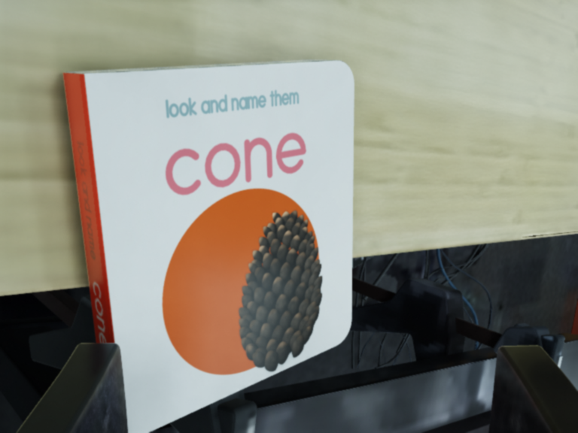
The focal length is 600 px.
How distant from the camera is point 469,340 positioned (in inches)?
71.51

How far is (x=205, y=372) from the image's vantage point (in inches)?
7.05

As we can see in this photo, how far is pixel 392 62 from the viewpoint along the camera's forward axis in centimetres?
22.5

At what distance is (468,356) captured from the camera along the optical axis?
0.43 m

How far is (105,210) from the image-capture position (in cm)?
14.8

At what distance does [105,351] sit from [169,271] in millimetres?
62

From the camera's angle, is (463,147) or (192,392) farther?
(463,147)

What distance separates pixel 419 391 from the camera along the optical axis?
1.236ft

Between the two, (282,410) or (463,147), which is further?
(282,410)

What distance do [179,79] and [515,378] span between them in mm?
105

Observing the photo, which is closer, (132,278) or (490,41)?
(132,278)

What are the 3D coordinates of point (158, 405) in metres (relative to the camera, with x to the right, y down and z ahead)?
(-0.037, 0.054, 0.170)

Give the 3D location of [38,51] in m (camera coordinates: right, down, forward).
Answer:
(-0.059, -0.039, 0.143)

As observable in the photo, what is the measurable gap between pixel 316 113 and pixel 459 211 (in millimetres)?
116

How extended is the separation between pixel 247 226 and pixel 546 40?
0.656ft

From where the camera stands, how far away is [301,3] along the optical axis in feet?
0.63

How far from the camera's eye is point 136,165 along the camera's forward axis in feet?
0.49

